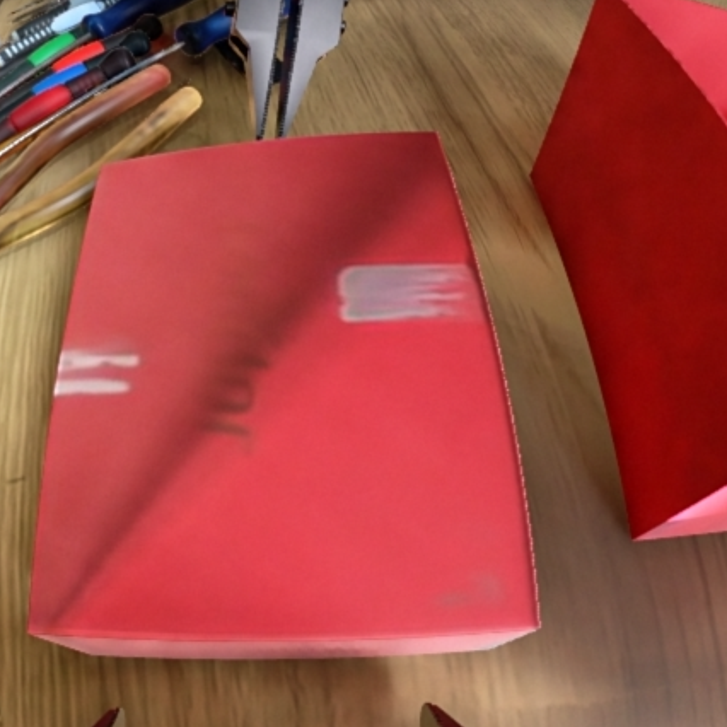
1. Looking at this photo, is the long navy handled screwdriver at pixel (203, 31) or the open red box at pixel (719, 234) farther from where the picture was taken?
long navy handled screwdriver
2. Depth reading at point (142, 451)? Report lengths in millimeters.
110
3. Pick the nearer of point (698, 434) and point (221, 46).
point (698, 434)
